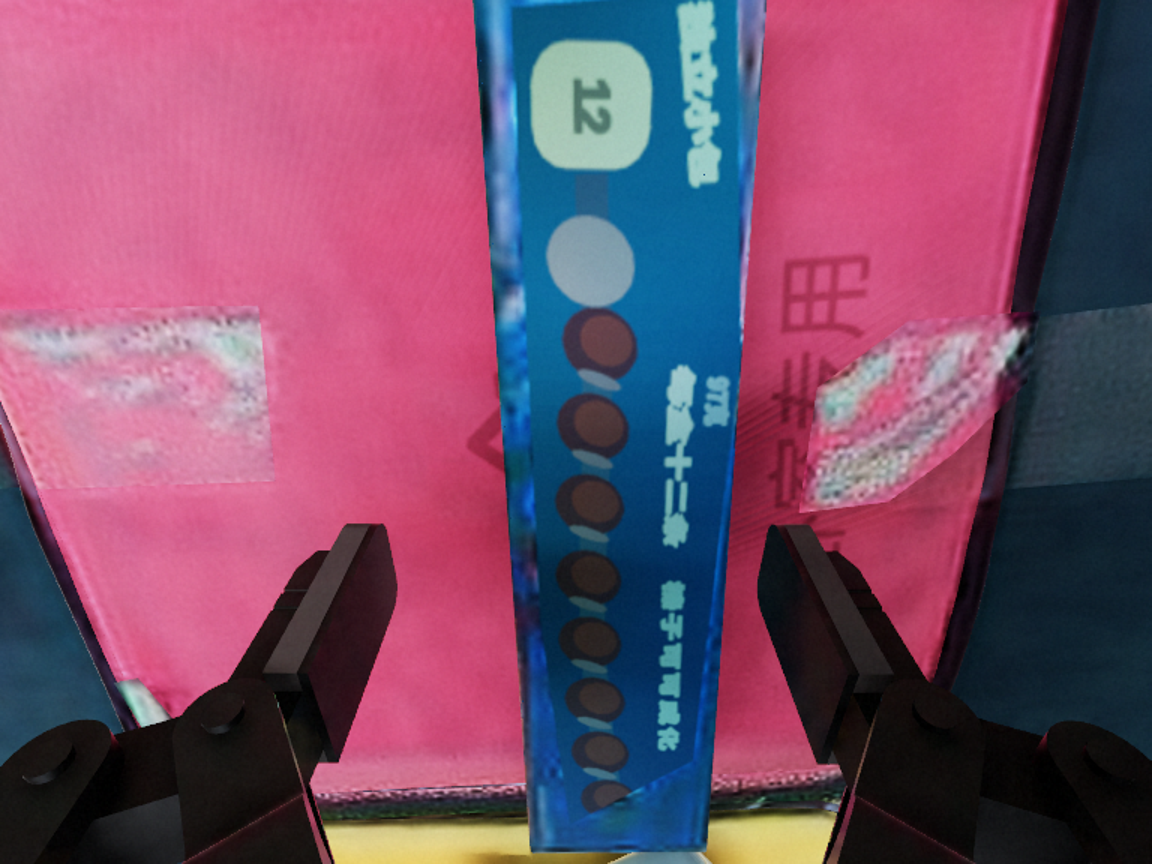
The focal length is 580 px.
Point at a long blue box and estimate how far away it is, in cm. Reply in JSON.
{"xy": [618, 203], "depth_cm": 10.7}
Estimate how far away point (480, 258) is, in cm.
15.7
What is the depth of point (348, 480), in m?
0.180
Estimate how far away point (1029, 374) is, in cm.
17.0
